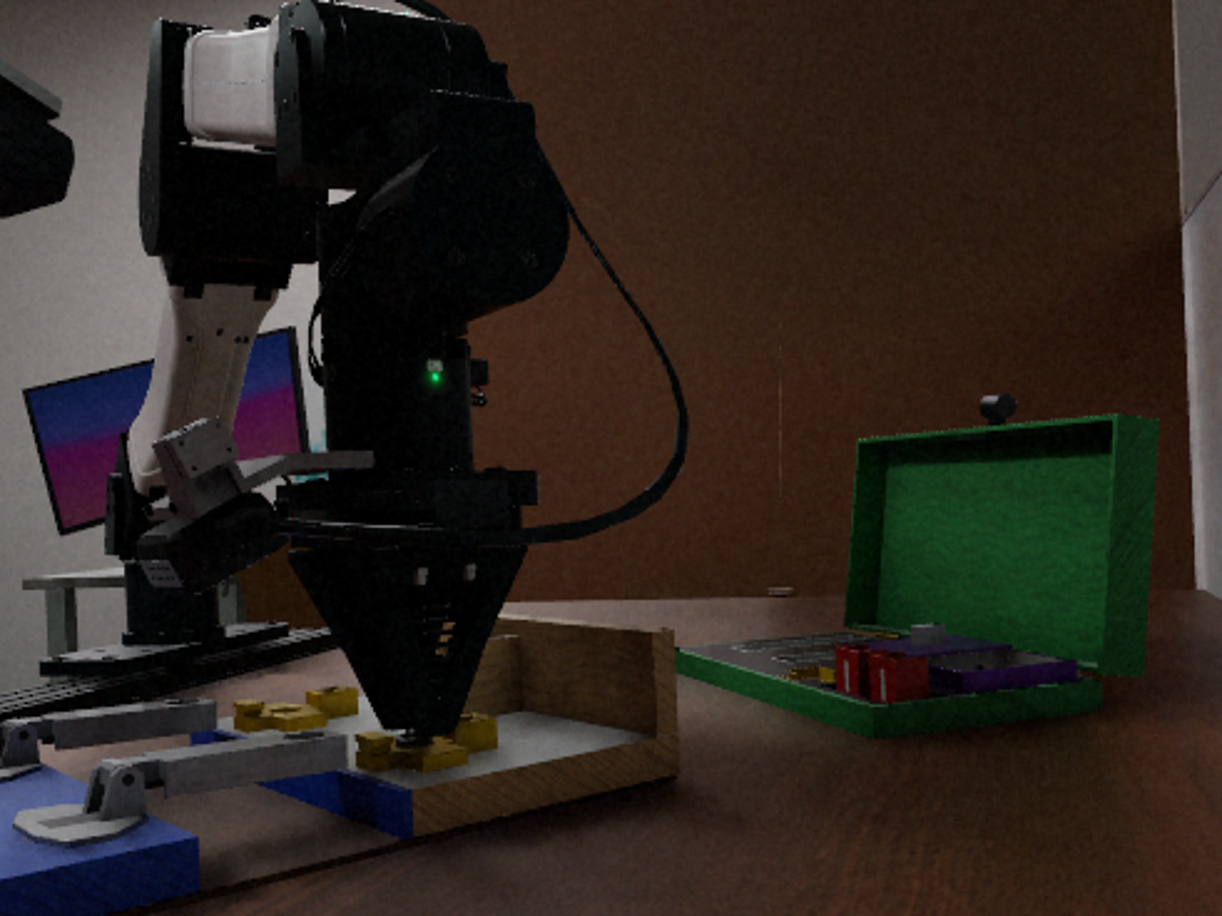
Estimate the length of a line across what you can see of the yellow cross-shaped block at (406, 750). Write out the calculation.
Actual size ≈ 5.9 cm
Edges: (356, 759), (497, 735)
Size in pixels = √((497 − 356)² + (759 − 735)²) = 143 px
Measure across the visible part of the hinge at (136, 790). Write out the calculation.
Actual size ≈ 11.1 cm
Edges: (14, 829), (328, 731)
Size in pixels = √((328 − 14)² + (829 − 731)²) = 329 px
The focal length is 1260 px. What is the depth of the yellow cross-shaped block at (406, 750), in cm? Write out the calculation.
Distance = focal length × actual size / size in pixels = 1260 × 5.9 / 143 = 52.0 cm
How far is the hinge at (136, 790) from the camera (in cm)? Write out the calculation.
Distance = focal length × actual size / size in pixels = 1260 × 11.1 / 329 = 42.5 cm
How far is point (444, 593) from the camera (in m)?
0.49
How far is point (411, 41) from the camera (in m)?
0.48
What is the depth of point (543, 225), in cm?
42.6
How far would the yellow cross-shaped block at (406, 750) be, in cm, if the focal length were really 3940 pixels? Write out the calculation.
Distance = focal length × actual size / size in pixels = 3940 × 5.9 / 143 = 162.6 cm
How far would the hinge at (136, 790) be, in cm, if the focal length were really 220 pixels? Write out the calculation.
Distance = focal length × actual size / size in pixels = 220 × 11.1 / 329 = 7.4 cm
